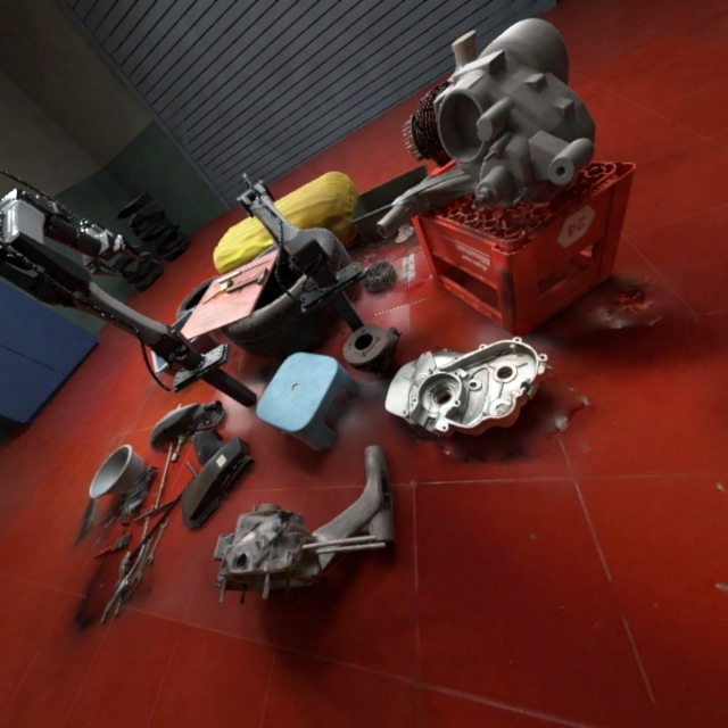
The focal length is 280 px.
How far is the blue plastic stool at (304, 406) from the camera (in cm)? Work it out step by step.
True size ≈ 23.6 cm
Opposite edges: (291, 434), (329, 357)
Size in the image = √((329 − 291)² + (434 − 357)²) = 86 px
Distance = focal length × true size ÷ size in the image = 280 × 23.6 ÷ 86 = 76.8 cm
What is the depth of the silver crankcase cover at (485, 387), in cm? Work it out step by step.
True size ≈ 35.8 cm
Opposite edges: (385, 404), (545, 377)
Size in the image = √((545 − 385)² + (404 − 377)²) = 162 px
Distance = focal length × true size ÷ size in the image = 280 × 35.8 ÷ 162 = 61.9 cm
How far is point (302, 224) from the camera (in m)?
1.36
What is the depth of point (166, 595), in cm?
74.9
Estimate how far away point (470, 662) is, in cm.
43.0
